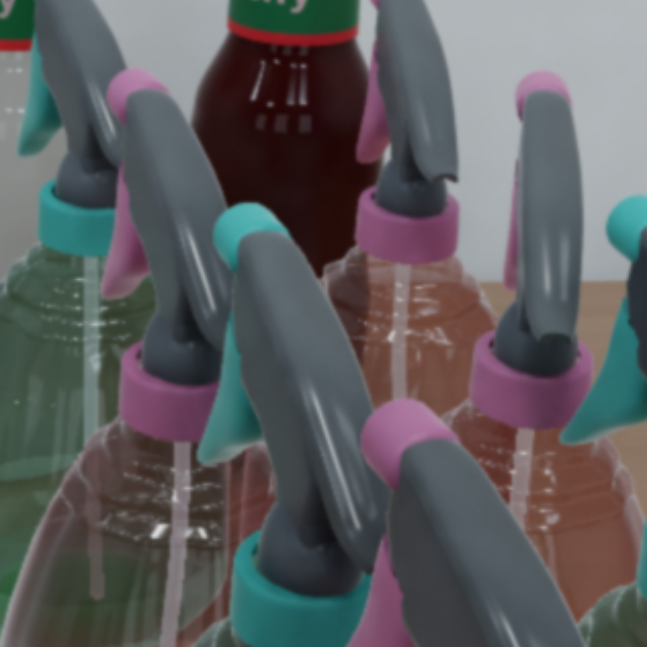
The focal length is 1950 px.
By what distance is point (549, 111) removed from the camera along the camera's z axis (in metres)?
0.476

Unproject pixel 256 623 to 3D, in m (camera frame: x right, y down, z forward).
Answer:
(-0.013, 0.057, 0.380)

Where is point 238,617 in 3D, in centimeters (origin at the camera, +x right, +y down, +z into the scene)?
(-1.6, 5.7, 38.5)

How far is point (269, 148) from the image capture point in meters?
0.630

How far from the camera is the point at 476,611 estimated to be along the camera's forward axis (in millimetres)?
296

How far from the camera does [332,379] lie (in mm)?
364

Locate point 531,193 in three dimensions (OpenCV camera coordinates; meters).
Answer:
(0.049, -0.030, 0.455)

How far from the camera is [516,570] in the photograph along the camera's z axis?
299mm

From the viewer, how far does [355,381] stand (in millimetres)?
366

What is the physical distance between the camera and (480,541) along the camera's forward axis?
302mm

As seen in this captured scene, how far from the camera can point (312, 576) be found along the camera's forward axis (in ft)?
1.225

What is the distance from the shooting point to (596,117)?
0.837 metres
